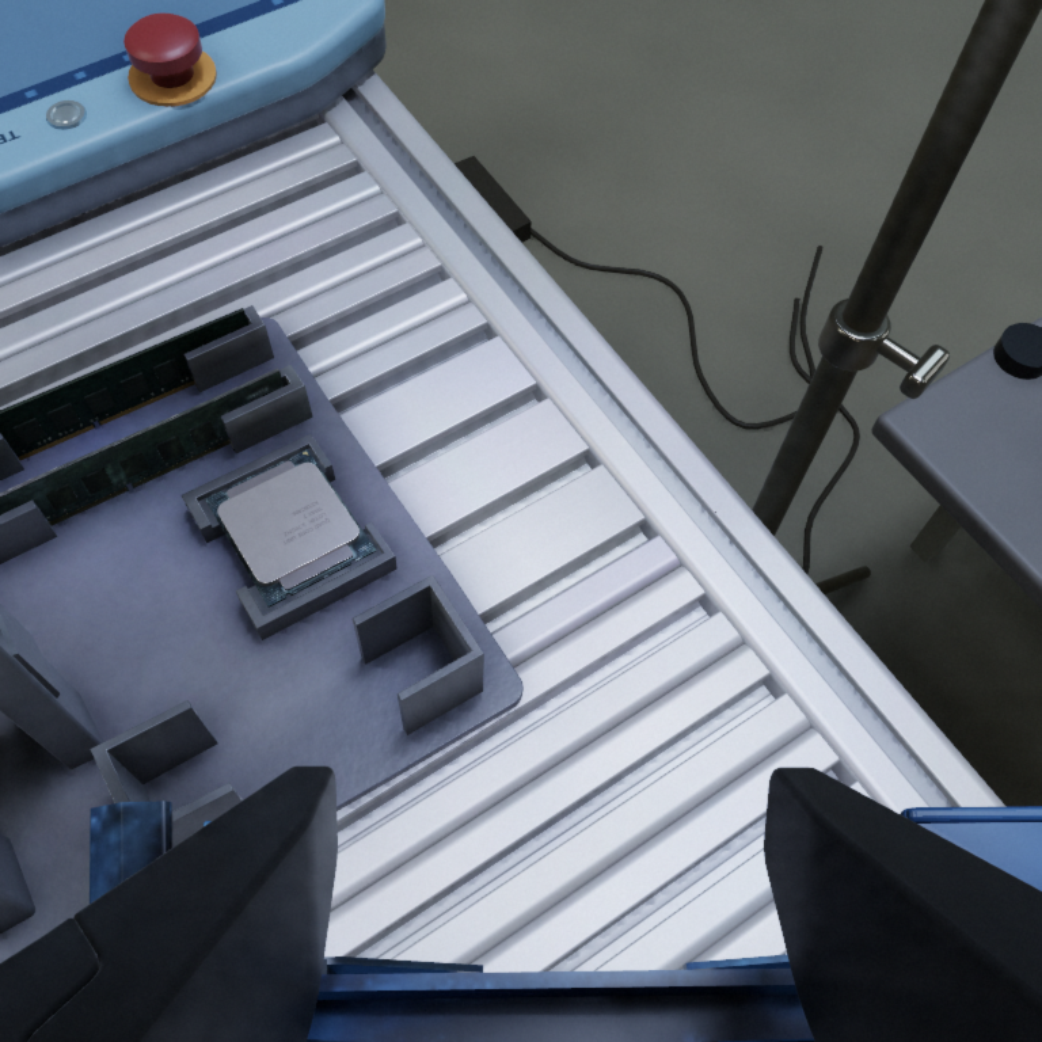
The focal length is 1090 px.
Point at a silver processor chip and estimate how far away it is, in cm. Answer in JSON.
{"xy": [299, 518], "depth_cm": 41.9}
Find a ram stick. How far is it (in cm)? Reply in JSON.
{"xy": [171, 375], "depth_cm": 45.1}
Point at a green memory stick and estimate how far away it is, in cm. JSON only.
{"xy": [177, 433], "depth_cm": 42.6}
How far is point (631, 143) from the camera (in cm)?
148.5
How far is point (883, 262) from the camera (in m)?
0.548
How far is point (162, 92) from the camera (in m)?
0.500
